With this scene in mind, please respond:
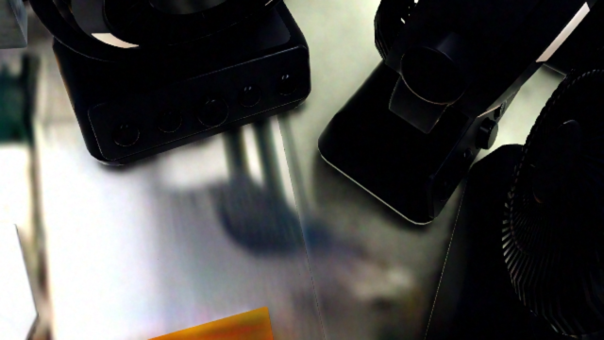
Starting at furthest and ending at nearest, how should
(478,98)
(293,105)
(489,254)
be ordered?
(293,105) > (489,254) > (478,98)

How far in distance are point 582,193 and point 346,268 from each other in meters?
0.217

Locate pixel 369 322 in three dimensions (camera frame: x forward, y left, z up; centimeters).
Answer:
(45.1, -5.3, -12.0)

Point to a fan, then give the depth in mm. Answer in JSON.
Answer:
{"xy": [440, 121], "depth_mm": 465}

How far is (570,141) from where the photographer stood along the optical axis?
315mm

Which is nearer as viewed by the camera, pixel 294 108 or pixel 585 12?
pixel 585 12

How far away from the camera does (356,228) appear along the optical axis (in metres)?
0.486

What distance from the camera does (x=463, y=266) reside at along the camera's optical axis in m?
0.434

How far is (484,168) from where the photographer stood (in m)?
0.484

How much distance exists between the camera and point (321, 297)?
0.454 metres

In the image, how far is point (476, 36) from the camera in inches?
12.94

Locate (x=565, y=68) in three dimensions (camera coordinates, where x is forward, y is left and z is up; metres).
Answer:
(0.584, -0.268, 0.103)

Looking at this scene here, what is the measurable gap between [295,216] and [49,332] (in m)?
0.205

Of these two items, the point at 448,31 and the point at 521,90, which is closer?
the point at 448,31

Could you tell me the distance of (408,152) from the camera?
0.448 meters

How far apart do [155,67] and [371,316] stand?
10.18 inches

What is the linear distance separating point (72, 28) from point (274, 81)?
0.171 metres

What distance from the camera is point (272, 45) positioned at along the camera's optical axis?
47.5 cm
